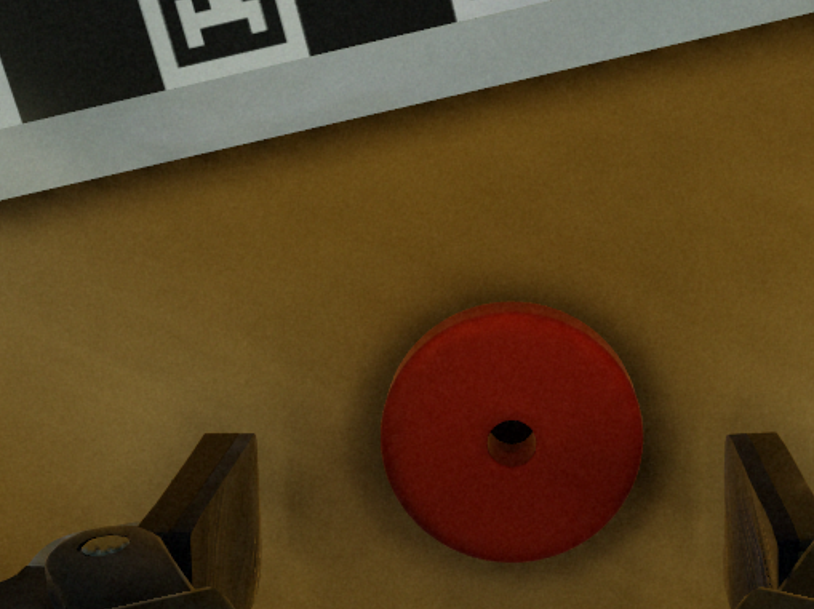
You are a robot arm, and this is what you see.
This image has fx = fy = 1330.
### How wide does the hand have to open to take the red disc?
37 millimeters

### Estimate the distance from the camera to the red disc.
187 millimeters

